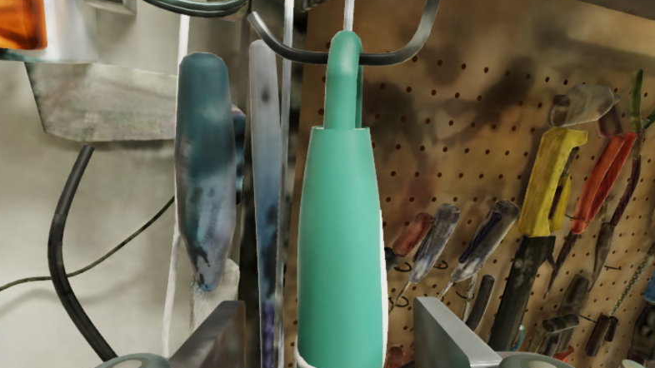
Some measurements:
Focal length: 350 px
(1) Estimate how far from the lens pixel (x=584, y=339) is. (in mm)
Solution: 522
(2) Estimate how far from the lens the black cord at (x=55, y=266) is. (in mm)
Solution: 173
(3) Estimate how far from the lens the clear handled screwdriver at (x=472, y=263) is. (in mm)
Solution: 292
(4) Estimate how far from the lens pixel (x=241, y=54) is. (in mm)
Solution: 259
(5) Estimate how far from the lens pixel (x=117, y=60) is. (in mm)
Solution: 252
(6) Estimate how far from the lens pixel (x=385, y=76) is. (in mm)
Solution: 287
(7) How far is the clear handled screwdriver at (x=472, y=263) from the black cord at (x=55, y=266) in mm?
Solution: 280
